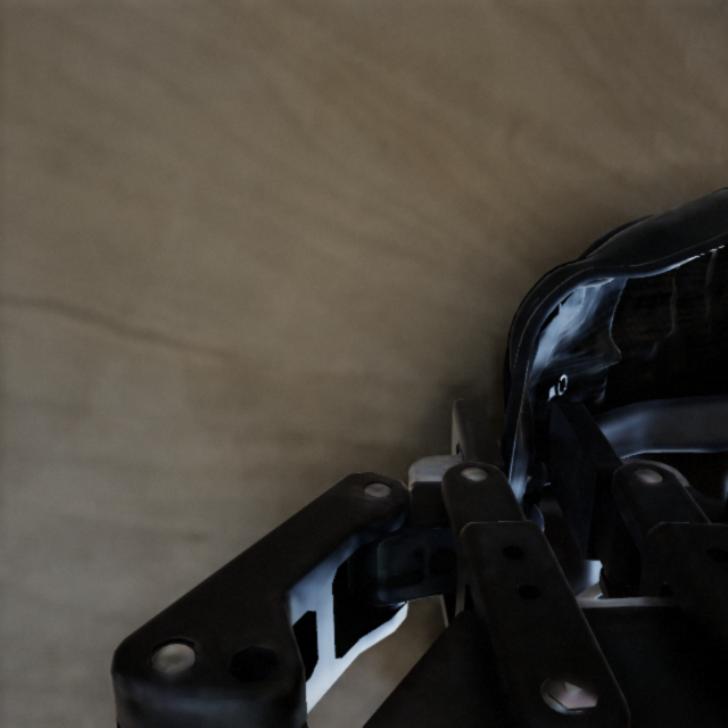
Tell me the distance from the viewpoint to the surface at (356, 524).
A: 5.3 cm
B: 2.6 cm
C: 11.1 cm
C
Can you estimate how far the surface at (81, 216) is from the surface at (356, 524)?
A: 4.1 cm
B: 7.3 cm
B
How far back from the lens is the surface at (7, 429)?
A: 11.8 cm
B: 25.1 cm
A
